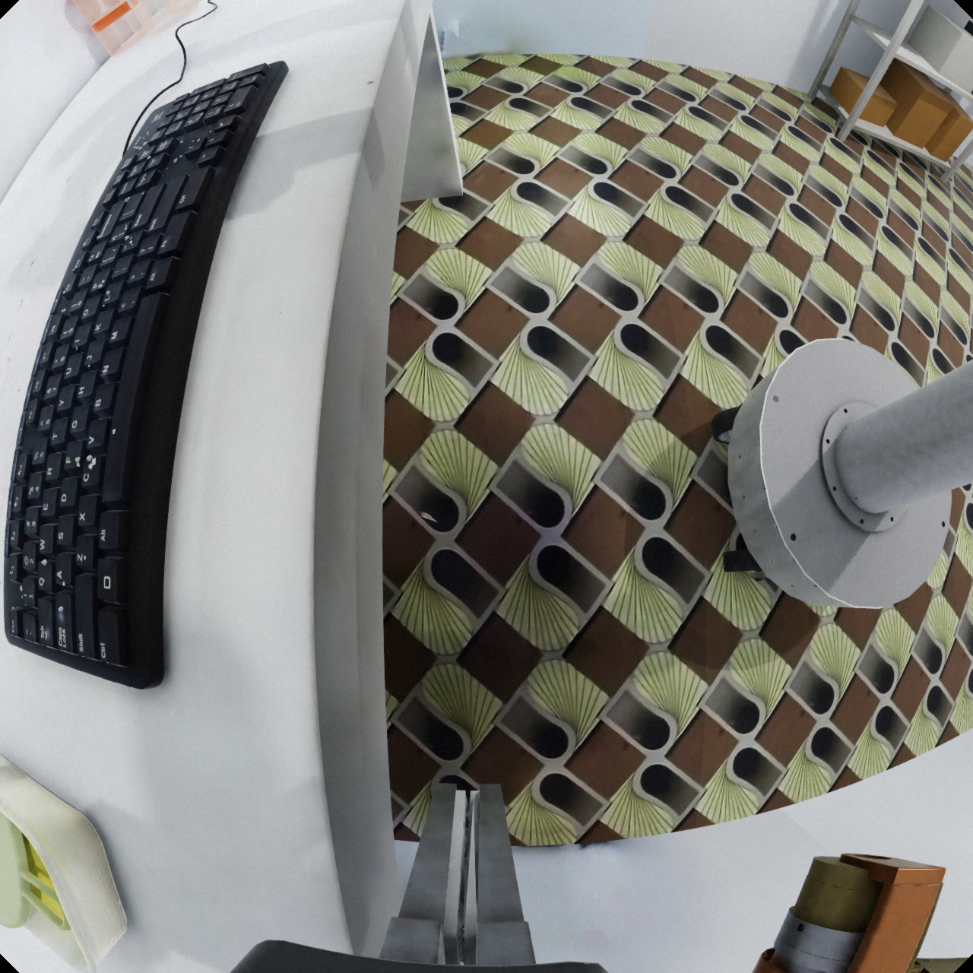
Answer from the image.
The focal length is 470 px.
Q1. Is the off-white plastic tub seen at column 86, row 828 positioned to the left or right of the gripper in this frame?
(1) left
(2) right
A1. 1

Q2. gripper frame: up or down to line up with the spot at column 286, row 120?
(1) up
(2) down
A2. 1

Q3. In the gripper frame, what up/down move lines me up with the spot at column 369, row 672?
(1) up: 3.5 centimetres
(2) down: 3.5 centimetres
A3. 2

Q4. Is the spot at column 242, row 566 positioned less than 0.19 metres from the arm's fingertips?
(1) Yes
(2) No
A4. 1

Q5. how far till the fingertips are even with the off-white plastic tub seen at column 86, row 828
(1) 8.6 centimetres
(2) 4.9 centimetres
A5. 2

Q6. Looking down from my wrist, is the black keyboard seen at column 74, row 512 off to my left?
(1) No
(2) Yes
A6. 2

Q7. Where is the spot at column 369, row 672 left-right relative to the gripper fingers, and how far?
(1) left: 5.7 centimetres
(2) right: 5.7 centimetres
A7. 1

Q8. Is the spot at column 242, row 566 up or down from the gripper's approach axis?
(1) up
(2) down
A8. 1

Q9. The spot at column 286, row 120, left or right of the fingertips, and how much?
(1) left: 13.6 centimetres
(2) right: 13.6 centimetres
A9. 1

